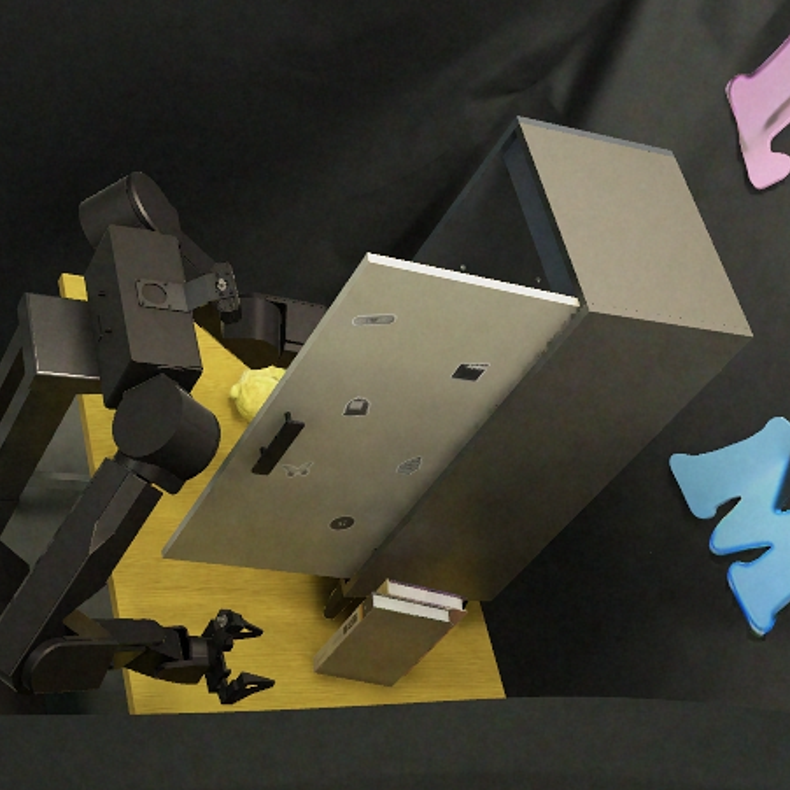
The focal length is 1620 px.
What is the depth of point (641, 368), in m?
2.52
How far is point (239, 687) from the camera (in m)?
2.53
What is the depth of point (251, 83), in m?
3.42
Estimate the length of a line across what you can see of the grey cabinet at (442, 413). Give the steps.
Actual size ~ 96.3 cm
Endpoints: (285, 570), (683, 173)
Size in pixels = sqrt((683 - 285)**2 + (570 - 173)**2) = 562 px
